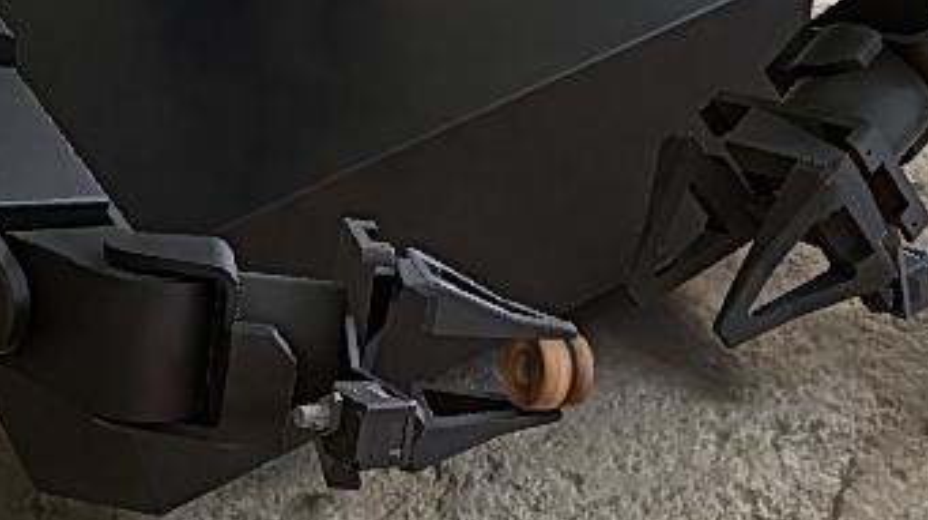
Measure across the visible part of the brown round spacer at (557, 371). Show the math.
Physical span ≈ 3.9 cm
Endpoints: (504, 371), (592, 371)
Apparent span = 592 - 504 = 88 px
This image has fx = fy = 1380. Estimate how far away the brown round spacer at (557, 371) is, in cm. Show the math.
Depth = focal length * physical span / apparent span = 1380 * 3.9 / 88 = 61.2 cm
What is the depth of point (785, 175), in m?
0.60
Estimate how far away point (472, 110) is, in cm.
76.5
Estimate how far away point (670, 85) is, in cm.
83.3
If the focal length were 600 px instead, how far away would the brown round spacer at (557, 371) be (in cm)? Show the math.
Depth = focal length * physical span / apparent span = 600 * 3.9 / 88 = 26.6 cm
